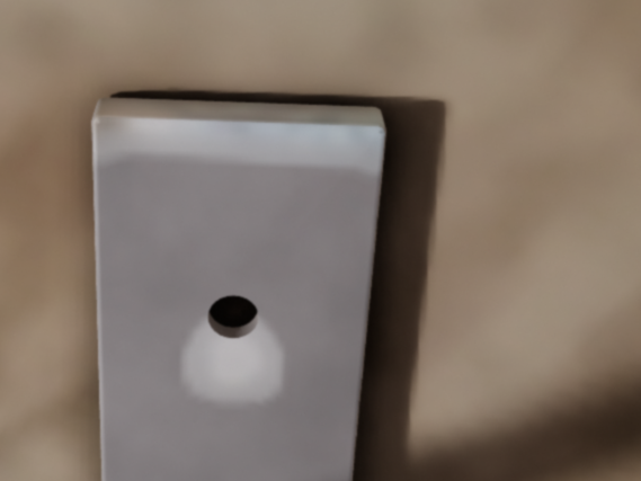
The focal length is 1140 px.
What's the z-distance of pixel (620, 159) from the camera?
(A) 54 millimeters (B) 296 millimeters (C) 168 millimeters (D) 95 millimeters
D
How far away from the viewer does pixel (460, 411) sit?
(A) 63 millimeters (B) 107 millimeters (C) 38 millimeters
B
Work out how far pixel (357, 407) is from the camera's viewpoint.
(A) 454 millimeters (B) 100 millimeters (C) 47 millimeters (D) 213 millimeters
B
Depth to pixel (176, 375), please.
(A) 24 millimeters (B) 38 millimeters (C) 97 millimeters (D) 61 millimeters
C
What is the depth value of pixel (429, 211)?
(A) 161 millimeters (B) 96 millimeters
B
Find the distance between pixel (620, 159) and pixel (429, 211).
16 millimeters
how far pixel (26, 252) from pixel (460, 411)
(A) 24 millimeters (B) 42 millimeters
B
Roughly how far is pixel (357, 407) from pixel (573, 59) in the actual scene?
(A) 35 millimeters (B) 22 millimeters (C) 54 millimeters
A
